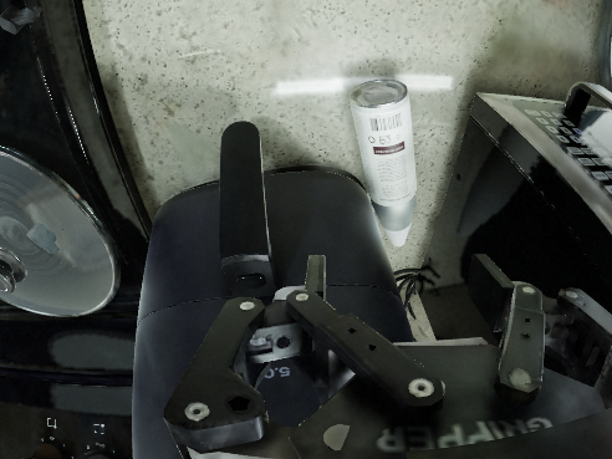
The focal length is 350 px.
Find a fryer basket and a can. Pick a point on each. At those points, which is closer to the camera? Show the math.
Fryer basket: at (321, 213), depth ≈ 31.0 cm
Can: at (375, 105), depth ≈ 27.3 cm
Compare the depths: 27.3 < 31.0
Answer: can
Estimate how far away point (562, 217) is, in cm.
21.3
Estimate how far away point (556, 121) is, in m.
0.261
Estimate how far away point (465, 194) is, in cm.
35.0
